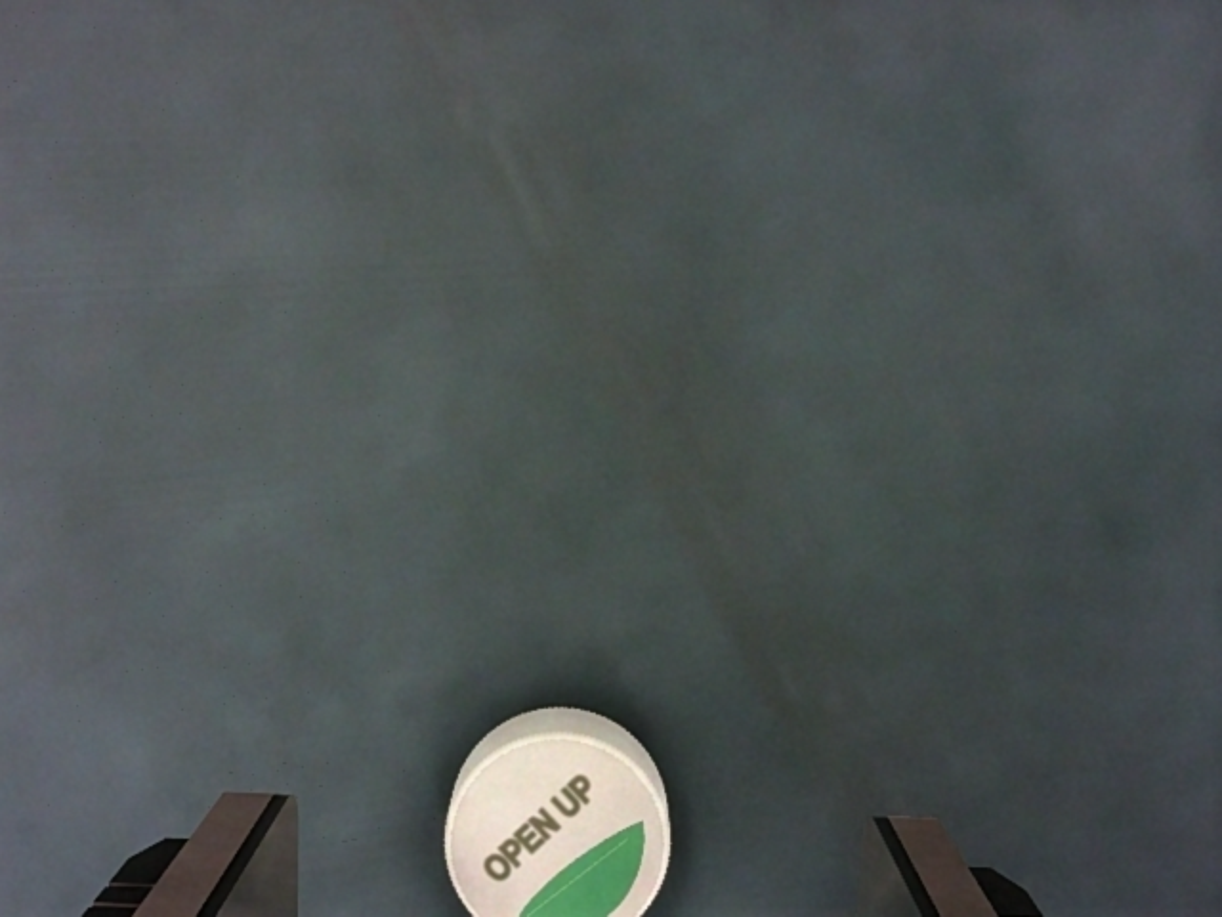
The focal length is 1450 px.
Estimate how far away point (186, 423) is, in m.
0.20
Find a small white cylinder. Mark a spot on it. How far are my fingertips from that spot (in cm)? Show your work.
Where the fingertips would meet: at (577, 903), depth ~ 14.7 cm
Small white cylinder: at (514, 801), depth ~ 19.3 cm
Forward = object depth - fingertip depth = 19.3 - 14.7 = 4.6 cm
Right of the fingertips ~ -0.9 cm
Down from the fingertips ~ 0.1 cm
Straight-line distance = sqrt(forward**2 + right**2 + down**2) = sqrt(4.6**2 + (-0.9)**2 + 0.1**2) = 4.7 cm
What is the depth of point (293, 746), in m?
0.21
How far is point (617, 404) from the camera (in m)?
0.20
